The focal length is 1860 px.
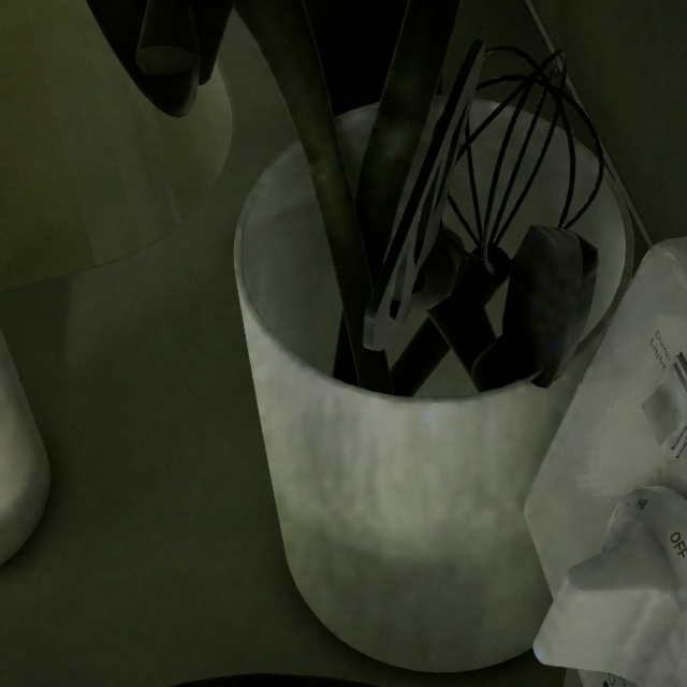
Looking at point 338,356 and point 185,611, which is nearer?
point 338,356

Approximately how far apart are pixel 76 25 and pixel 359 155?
0.578m

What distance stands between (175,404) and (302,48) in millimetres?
225

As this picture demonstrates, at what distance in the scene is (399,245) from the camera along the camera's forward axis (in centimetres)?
39.5

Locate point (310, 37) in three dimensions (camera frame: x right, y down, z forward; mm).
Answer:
(-10, -93, 565)

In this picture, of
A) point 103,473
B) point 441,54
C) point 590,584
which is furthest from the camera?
point 103,473

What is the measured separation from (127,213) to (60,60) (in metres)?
0.130

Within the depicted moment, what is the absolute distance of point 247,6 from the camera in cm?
55.6

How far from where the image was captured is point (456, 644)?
2.121 feet

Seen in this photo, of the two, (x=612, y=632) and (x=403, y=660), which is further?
(x=403, y=660)

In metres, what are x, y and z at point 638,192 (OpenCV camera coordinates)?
(0.123, -0.063, 0.780)

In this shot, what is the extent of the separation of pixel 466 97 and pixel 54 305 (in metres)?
0.373

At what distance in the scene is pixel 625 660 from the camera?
45.5cm

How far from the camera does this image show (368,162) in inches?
22.84

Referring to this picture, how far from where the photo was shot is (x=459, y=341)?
59.2cm

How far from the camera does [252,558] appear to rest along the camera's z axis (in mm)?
706

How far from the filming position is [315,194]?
605mm
